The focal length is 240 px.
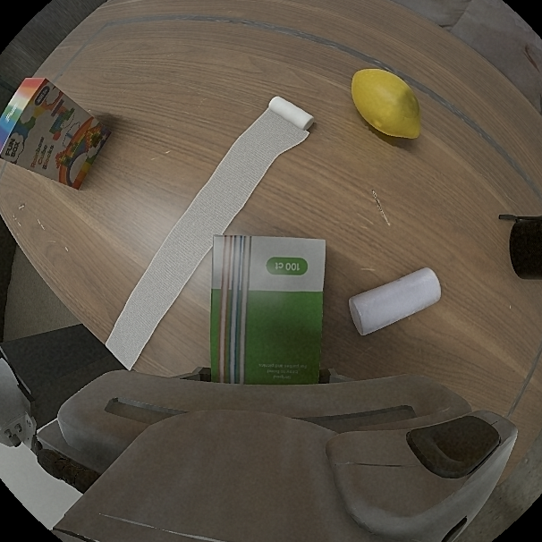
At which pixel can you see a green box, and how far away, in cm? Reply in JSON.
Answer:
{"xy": [285, 293], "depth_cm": 15.5}

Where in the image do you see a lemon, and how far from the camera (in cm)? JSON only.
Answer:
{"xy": [384, 96], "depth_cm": 15.5}

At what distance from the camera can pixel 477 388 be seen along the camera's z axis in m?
0.20

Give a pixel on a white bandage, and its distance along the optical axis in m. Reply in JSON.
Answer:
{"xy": [250, 146], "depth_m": 0.213}

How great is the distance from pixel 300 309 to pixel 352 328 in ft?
0.27

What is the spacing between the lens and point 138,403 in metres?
0.09

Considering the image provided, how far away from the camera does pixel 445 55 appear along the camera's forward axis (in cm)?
20.0

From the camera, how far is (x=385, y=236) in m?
0.21

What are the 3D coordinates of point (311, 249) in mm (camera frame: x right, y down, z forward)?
(26, -14, 155)

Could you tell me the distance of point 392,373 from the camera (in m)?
0.21

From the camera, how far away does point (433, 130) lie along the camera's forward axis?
0.669 feet

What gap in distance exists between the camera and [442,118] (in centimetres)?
20.3

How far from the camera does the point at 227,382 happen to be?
15.8cm

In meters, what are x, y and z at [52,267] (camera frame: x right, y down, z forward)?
(-0.293, -0.002, 0.228)

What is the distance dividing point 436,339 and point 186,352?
257 millimetres

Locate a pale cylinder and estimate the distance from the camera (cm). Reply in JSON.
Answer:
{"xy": [387, 310], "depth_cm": 17.8}

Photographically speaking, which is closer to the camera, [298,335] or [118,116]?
[298,335]

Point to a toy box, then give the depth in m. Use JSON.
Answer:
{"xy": [65, 138], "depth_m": 0.165}

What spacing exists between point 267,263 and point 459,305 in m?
0.21

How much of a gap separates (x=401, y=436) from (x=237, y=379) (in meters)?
0.13

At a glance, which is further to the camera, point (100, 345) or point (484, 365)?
point (100, 345)

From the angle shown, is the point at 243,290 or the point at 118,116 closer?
the point at 243,290
